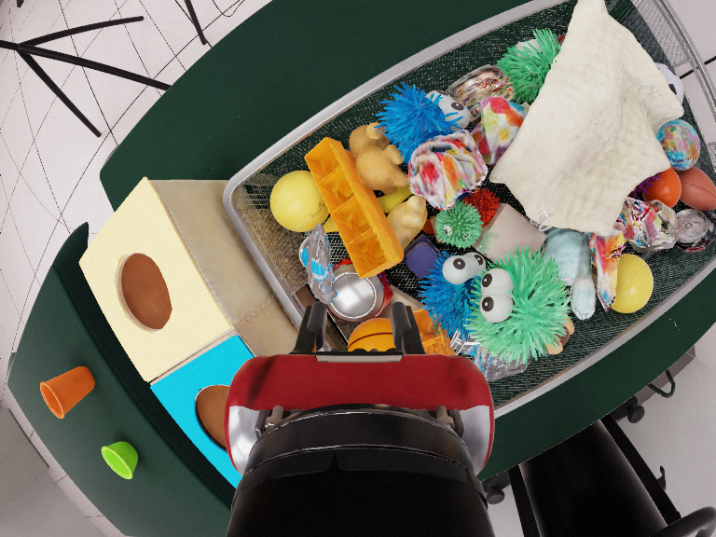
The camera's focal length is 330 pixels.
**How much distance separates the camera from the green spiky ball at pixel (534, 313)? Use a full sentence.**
From the lens, the green spiky ball at pixel (534, 313) is about 22.3 cm away.

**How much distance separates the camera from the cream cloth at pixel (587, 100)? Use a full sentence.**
From the lens, the cream cloth at pixel (587, 100) is about 19.2 cm away.

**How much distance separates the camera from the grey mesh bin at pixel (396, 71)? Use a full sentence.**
From the lens, the grey mesh bin at pixel (396, 71) is about 23.1 cm away.

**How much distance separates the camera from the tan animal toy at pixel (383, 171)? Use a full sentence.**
From the lens, the tan animal toy at pixel (383, 171) is about 27.2 cm away.

